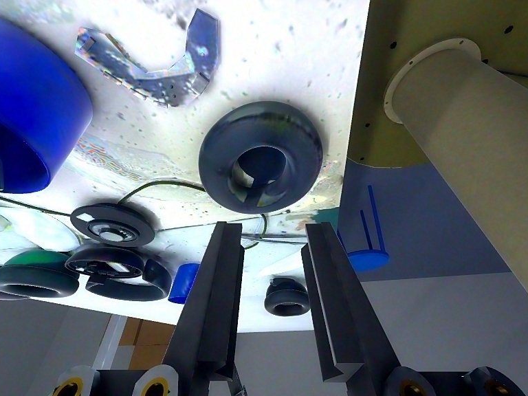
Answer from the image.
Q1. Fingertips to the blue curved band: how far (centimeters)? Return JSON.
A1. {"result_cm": 9.9}

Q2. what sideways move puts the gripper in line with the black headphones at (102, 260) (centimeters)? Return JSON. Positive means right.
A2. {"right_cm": -19.7}

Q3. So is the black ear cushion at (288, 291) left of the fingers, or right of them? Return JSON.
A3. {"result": "right"}

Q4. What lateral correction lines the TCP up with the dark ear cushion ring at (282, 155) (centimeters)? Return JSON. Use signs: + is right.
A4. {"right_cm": 0.8}

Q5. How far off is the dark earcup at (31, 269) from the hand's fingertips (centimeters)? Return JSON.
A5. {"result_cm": 31.7}

